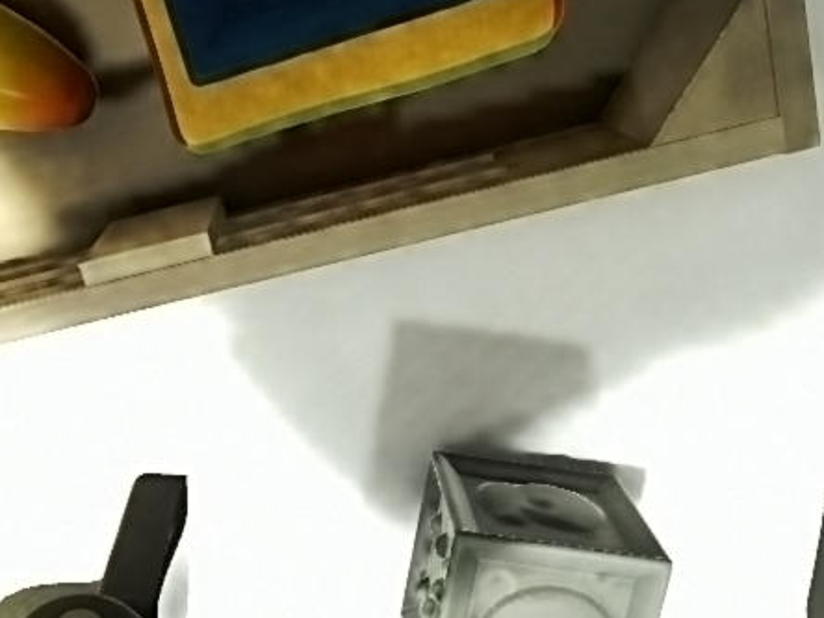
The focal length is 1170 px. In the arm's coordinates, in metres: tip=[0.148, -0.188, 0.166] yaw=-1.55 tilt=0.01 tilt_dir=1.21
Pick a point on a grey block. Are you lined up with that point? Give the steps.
Grey block: at (494, 570)
Where the gripper would land: (404, 265)
Gap right in the picture ≈ 0.022 m
Gap up in the picture ≈ -0.063 m
Picture right, in the arm's axes = (cos(yaw), sin(yaw)) = (cos(-1.55), sin(-1.55)) = (0.021, -1.000)
Picture up, in the arm's axes = (-sin(yaw), cos(yaw)) = (1.000, 0.021)
Move = gap right × picture right + gap up × picture up = 0.022 × (0.021, -1.000) + (-0.063) × (1.000, 0.021) = (-0.063, -0.023) m
New position = tip + move = (0.148, -0.188) + (-0.063, -0.023) = (0.085, -0.211) m
Length of the move = √((-0.063)² + (-0.023)²) = 0.067 m
Lined up (within 0.02 m)? 0.067 ≥ 0.02, so no
